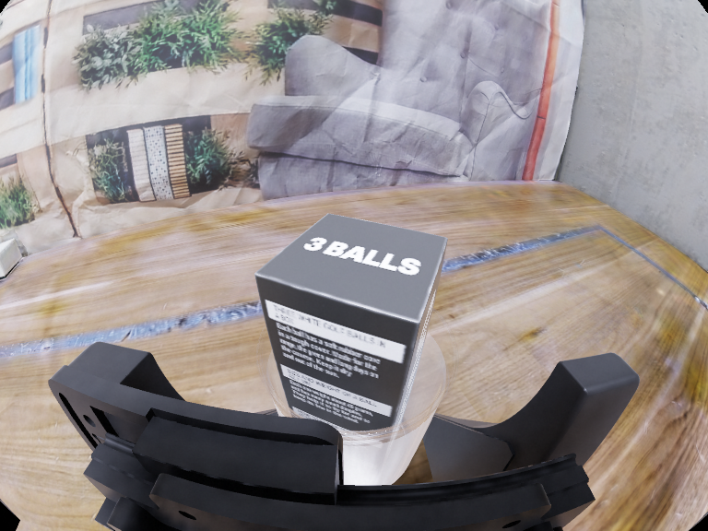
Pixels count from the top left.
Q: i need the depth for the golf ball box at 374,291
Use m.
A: 0.069 metres
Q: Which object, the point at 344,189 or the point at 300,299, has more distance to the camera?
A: the point at 344,189
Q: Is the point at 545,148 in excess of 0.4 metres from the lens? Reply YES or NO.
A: YES
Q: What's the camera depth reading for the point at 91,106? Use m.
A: 0.276 metres
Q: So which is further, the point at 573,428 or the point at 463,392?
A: the point at 463,392
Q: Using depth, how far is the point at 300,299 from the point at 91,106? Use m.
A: 0.491 metres
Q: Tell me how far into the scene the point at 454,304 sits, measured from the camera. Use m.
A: 0.266 metres
